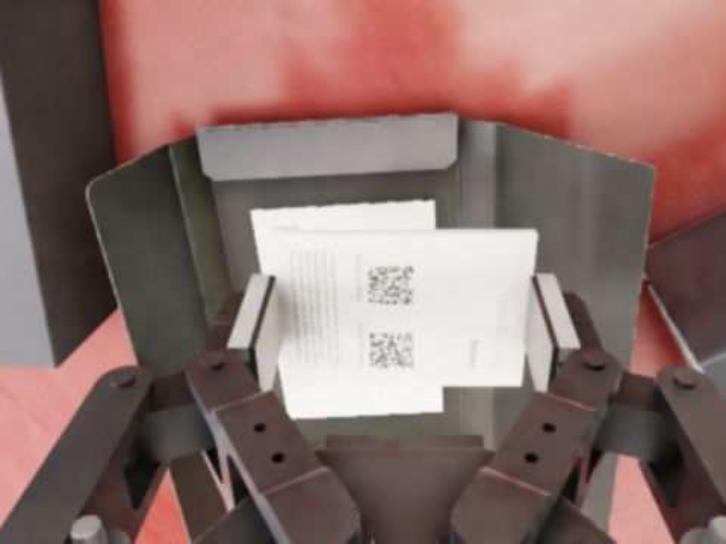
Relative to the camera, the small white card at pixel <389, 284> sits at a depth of 7.7 in.
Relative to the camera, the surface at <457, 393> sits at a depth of 12.6 in.
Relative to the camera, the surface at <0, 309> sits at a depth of 9.7 in.
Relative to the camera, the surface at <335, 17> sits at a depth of 9.6 in.
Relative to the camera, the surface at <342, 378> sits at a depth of 8.3 in.
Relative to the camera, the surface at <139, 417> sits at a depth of 5.9 in.
